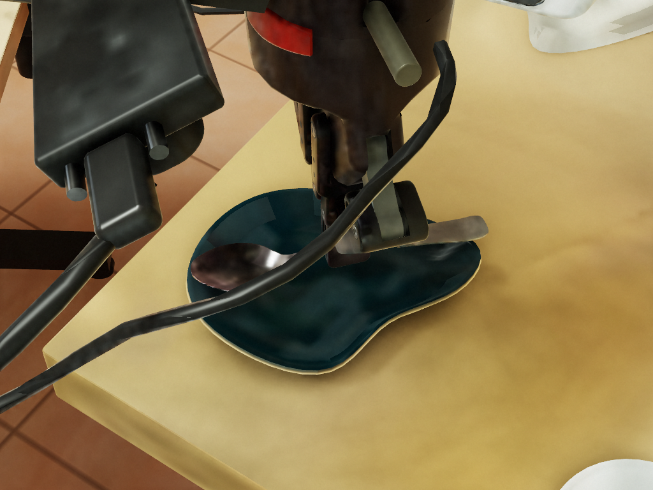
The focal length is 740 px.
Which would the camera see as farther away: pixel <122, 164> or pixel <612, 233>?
Pixel <612, 233>.
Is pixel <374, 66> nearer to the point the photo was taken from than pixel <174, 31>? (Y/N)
N.
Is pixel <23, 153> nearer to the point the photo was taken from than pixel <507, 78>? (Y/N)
N.
